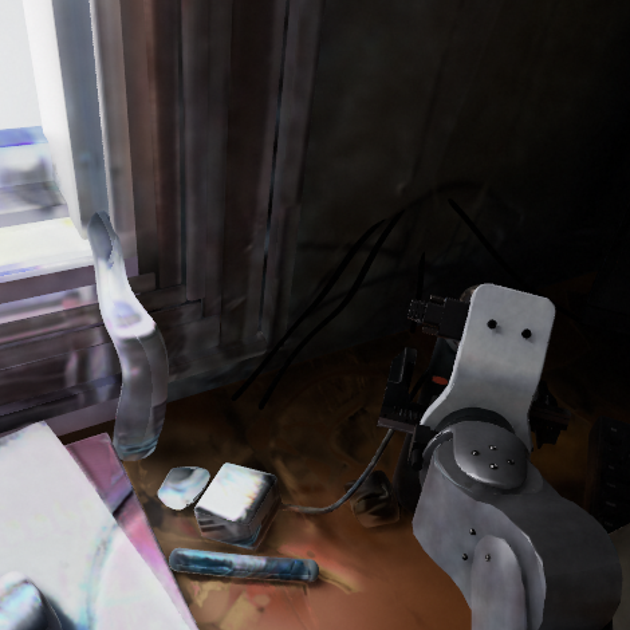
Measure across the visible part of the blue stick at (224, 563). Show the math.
Actual size ~ 10.8 cm
Edges: (169, 559), (318, 572)
Size in the image = sqrt((318 - 169)**2 + (572 - 559)**2) = 150 px
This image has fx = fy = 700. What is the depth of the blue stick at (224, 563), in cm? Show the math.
Distance from the camera = focal length * actual size / size in the image = 700 * 10.8 / 150 = 50.4 cm
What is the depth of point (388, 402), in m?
0.448
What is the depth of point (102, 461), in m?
0.531
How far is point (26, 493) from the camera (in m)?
0.498
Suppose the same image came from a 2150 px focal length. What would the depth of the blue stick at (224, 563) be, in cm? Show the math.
Distance from the camera = focal length * actual size / size in the image = 2150 * 10.8 / 150 = 154.8 cm
